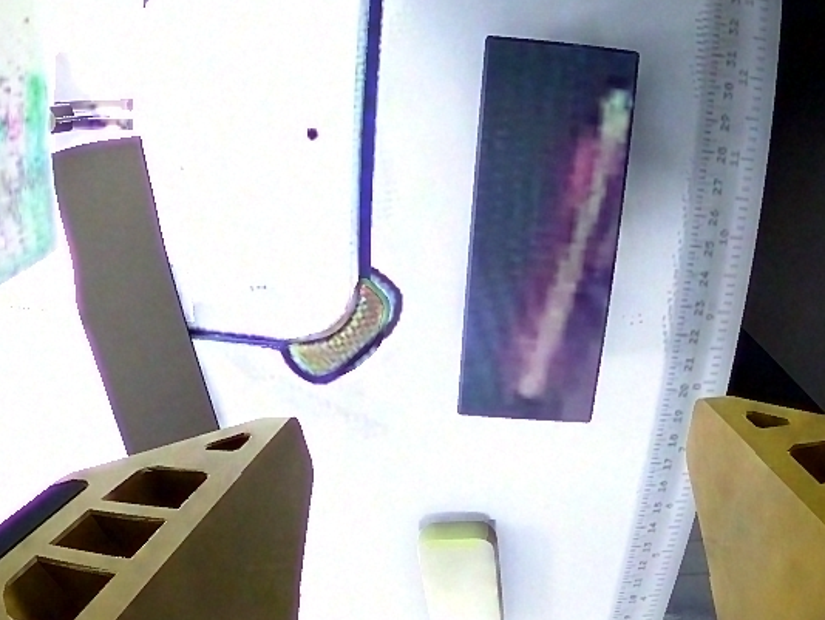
Between the spot at (532, 404) and the spot at (186, 422), the end-of-arm tool is nearest to the spot at (532, 404).
In the wrist camera view, aligning the jaws with the cream rounded block takes a move of 1.1cm left and 12.6cm down.
